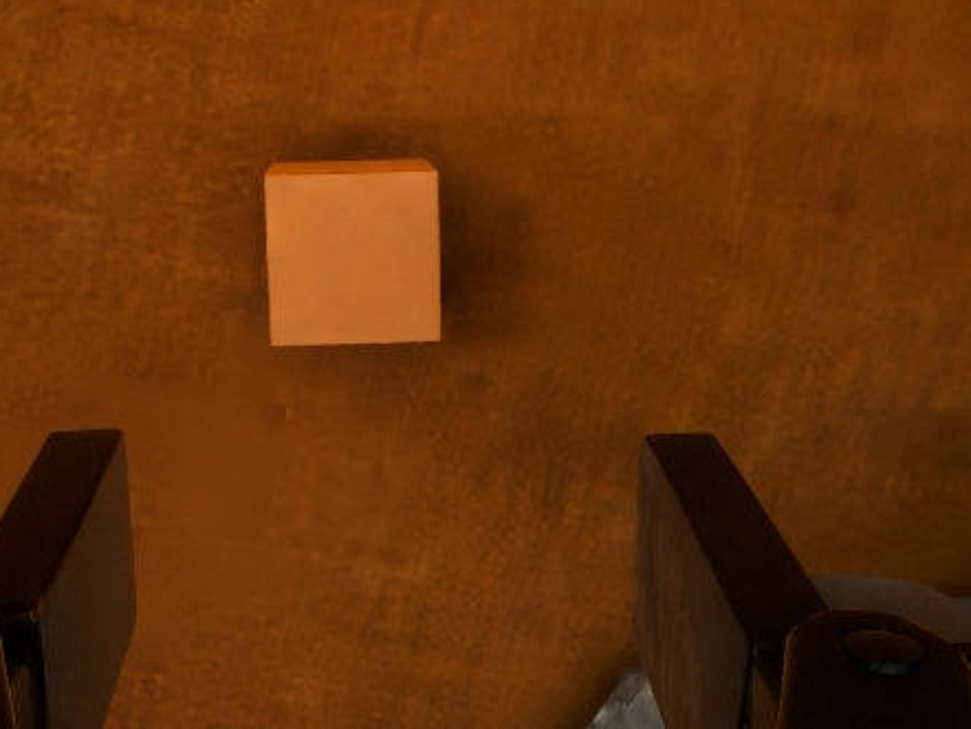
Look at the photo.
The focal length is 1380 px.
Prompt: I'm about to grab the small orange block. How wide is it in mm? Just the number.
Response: 25

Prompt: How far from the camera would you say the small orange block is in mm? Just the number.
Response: 201

